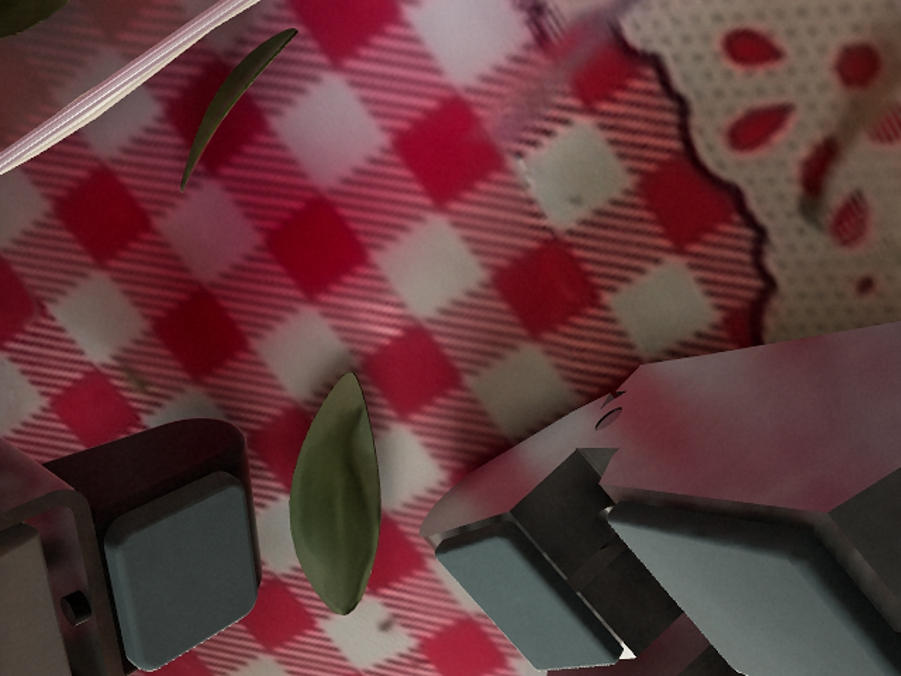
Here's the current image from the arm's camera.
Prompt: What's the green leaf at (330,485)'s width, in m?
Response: 0.013 m

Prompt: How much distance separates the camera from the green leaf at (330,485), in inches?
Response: 5.4 in

